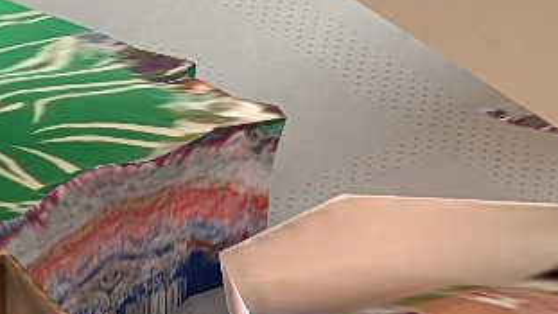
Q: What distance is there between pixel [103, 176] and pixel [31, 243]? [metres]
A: Looks like 0.06 meters.
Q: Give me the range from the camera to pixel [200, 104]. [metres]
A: Around 2.79 meters.
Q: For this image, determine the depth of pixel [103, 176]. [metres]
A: Pixel [103, 176] sits about 2.71 meters away.
